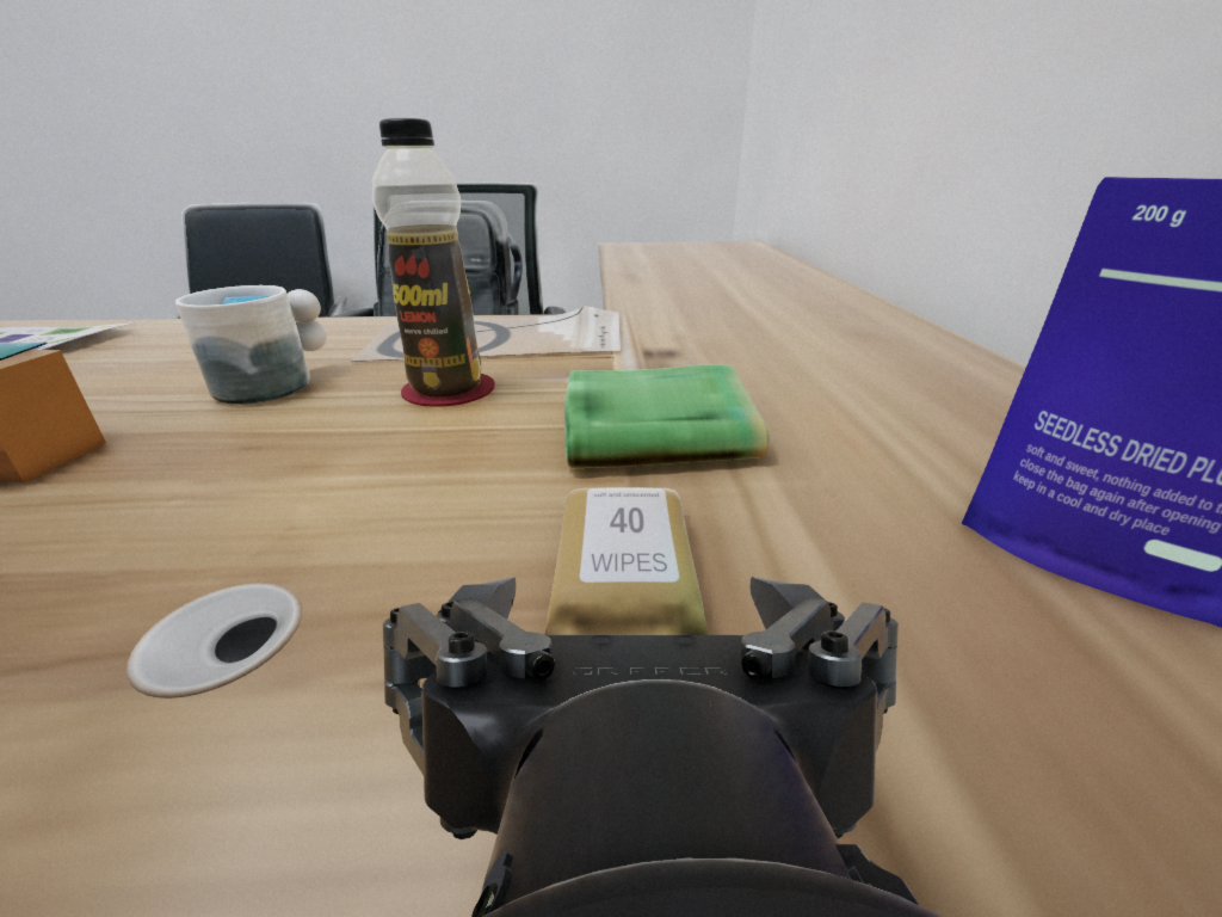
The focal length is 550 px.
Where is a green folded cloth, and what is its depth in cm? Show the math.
Location: (636, 424)
Edges: (564, 420), (757, 411)
Size in the image = sqrt((757 - 564)^2 + (420 - 411)^2) = 193 px
Real size ≈ 15.3 cm
Depth = focal length * real size / size in the image = 550 * 15.3 / 193 = 43.6 cm
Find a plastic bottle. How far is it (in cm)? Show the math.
Location: (430, 244)
Edges: (390, 270), (462, 261)
Size in the image = sqrt((462 - 390)^2 + (270 - 261)^2) = 73 px
Real size ≈ 6.4 cm
Depth = focal length * real size / size in the image = 550 * 6.4 / 73 = 48.2 cm
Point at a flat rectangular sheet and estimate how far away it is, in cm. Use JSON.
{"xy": [580, 322], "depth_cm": 75.9}
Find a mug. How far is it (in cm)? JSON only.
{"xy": [267, 334], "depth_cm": 51.1}
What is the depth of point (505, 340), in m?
0.699
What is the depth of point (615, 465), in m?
0.407
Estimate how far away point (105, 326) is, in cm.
74.8
